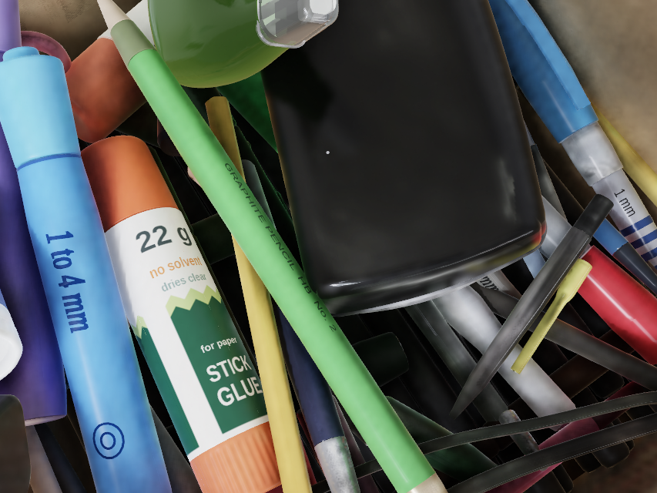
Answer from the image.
Pixel x=22, y=437 is it farther from camera than the dark grey pen at x=569, y=252? Yes or no?
Answer: No
Pixel x=21, y=271 is it farther from camera than pixel x=198, y=243? Yes or no?
Answer: No
Pixel x=234, y=259 is it farther from camera than the blue marker at x=82, y=258? Yes or no?
Answer: Yes
please estimate depth for pixel x=279, y=414
Measure in inches.
Answer: Approximately 7.0 in
